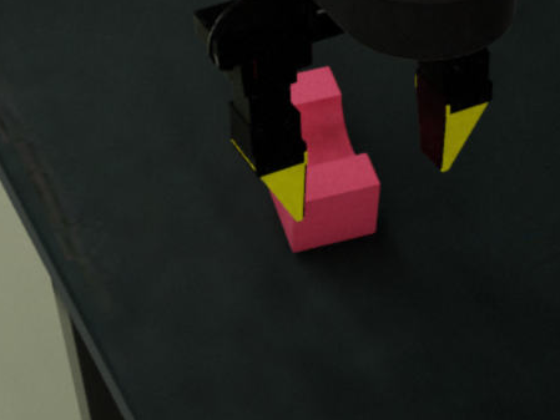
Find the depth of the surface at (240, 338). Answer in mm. 674 millimetres
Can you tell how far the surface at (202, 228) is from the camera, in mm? 711 millimetres
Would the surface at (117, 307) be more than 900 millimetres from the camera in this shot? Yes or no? no
